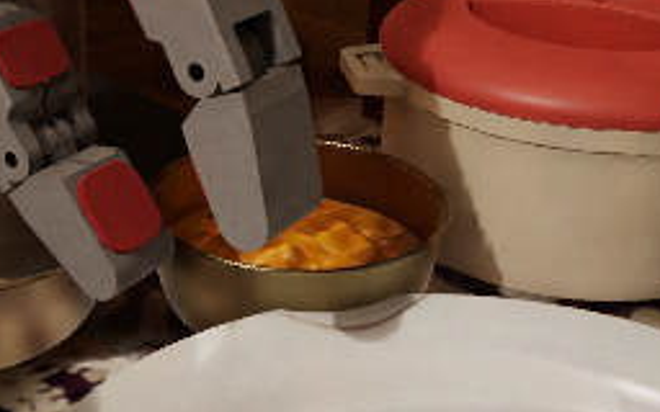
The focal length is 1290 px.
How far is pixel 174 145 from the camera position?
3.717ft

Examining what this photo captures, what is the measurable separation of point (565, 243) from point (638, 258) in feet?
0.103

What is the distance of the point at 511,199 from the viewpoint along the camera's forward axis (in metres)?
0.540

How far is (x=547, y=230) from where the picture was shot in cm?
54.0

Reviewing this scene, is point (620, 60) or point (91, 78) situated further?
point (91, 78)

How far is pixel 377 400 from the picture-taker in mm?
466

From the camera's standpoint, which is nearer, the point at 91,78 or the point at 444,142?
the point at 444,142

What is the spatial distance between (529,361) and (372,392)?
0.059 m

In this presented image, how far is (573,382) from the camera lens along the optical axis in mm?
469

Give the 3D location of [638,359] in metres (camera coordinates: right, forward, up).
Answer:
(0.111, 0.467, -0.056)

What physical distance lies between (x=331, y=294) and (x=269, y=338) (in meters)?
0.029

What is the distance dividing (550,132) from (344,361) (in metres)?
0.131

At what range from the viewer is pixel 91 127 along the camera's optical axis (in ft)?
1.520

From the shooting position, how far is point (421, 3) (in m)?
0.597

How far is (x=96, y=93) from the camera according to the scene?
1.233 m

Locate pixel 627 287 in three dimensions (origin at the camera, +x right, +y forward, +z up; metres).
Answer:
(0.126, 0.550, -0.035)
